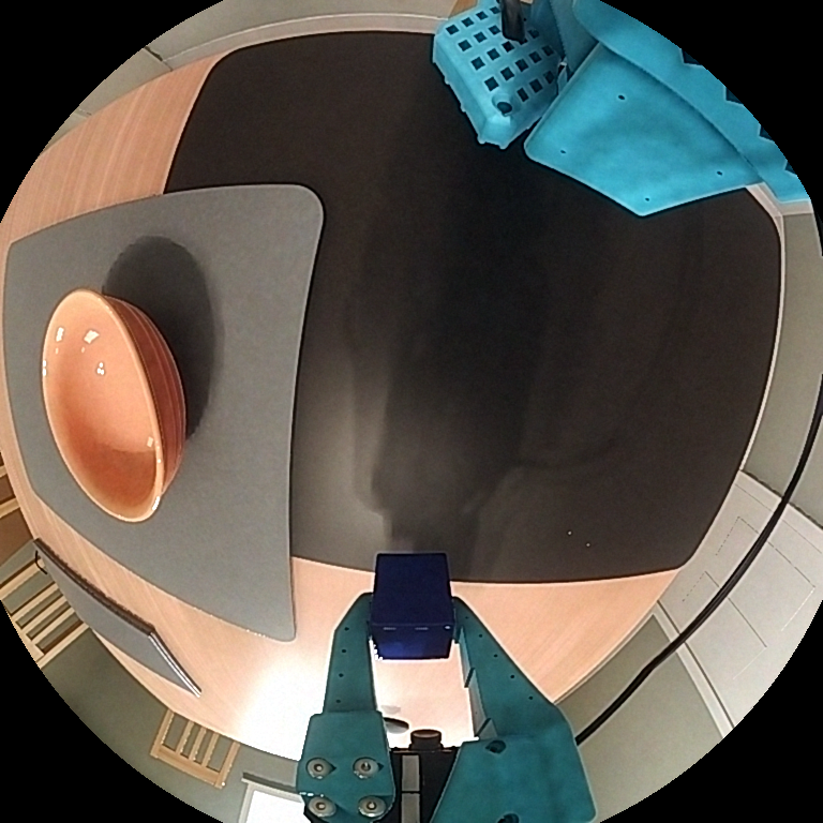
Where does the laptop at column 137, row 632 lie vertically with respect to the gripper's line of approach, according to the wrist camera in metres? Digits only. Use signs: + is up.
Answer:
-0.21
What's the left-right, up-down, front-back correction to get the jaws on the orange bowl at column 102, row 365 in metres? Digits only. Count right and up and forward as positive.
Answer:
(-0.16, +0.10, +0.02)
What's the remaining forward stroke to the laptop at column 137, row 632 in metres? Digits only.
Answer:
0.03
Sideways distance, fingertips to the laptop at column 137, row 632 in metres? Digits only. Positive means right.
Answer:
-0.33
